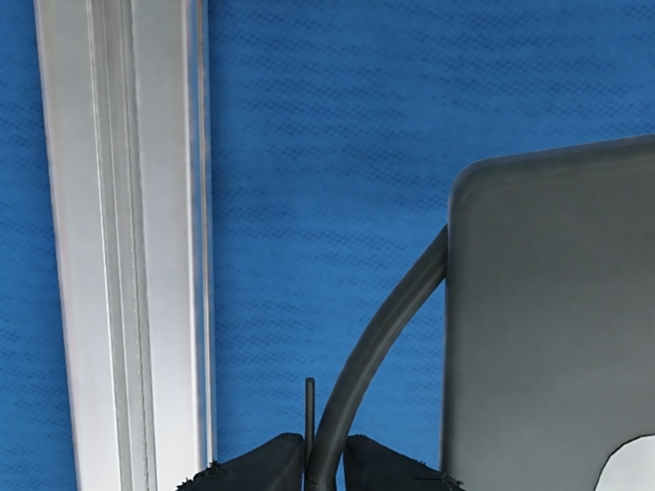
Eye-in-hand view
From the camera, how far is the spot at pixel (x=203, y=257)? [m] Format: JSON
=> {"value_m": 0.225}
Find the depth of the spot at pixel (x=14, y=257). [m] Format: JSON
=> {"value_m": 0.238}
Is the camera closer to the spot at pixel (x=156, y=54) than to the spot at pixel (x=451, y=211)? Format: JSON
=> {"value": false}
